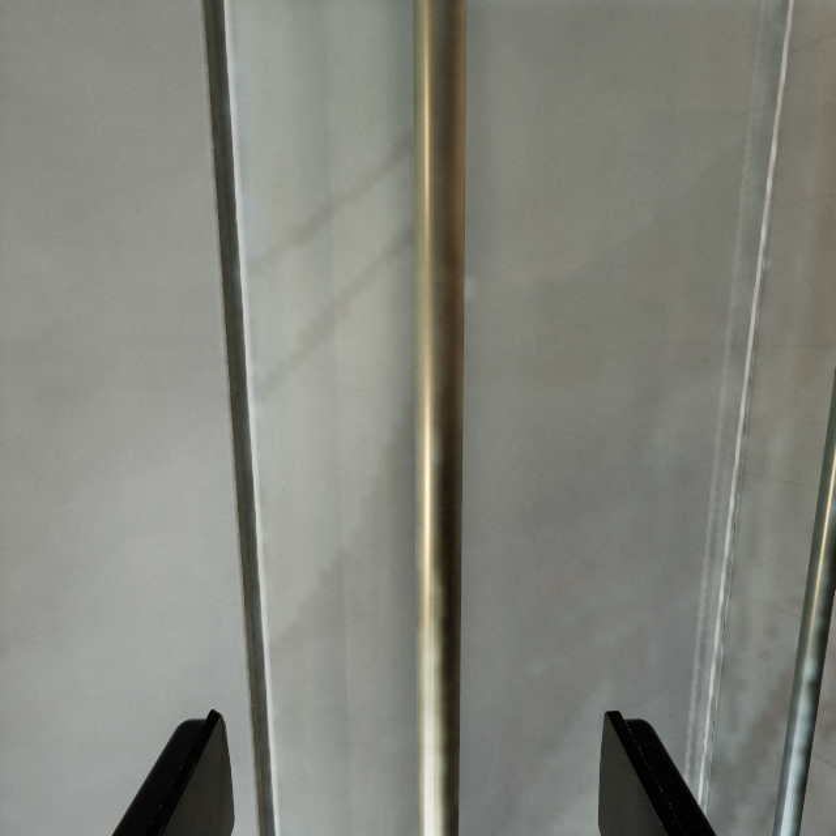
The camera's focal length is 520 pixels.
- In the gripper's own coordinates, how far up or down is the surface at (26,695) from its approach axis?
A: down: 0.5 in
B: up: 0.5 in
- A
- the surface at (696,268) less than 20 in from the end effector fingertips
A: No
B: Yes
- B
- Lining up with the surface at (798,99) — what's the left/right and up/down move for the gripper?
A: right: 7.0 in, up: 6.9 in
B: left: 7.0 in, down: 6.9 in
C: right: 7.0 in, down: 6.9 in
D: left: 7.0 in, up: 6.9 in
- A
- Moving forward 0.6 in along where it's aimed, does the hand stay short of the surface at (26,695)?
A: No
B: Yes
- B
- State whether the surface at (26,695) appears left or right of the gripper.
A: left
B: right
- A
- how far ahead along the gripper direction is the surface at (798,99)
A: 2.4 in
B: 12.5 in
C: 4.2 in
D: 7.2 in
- D
